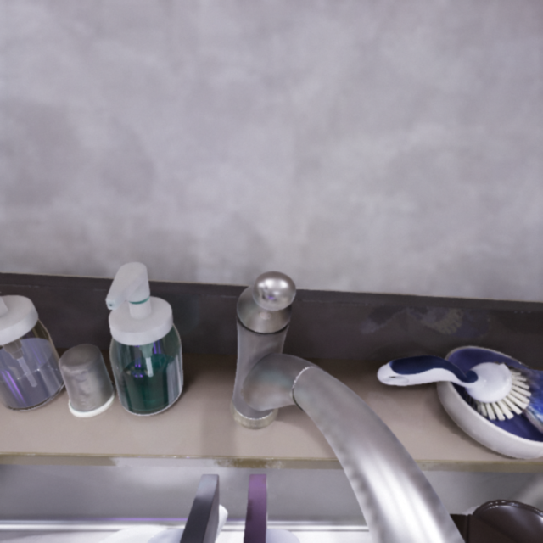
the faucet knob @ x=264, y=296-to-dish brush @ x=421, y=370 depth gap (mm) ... 174
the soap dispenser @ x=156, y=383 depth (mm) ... 312
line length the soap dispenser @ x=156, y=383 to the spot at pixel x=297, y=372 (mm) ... 177
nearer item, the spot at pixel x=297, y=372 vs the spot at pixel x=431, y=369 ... spot at pixel x=297, y=372
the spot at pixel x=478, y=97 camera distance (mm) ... 273
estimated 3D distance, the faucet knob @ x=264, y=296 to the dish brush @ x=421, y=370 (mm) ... 267
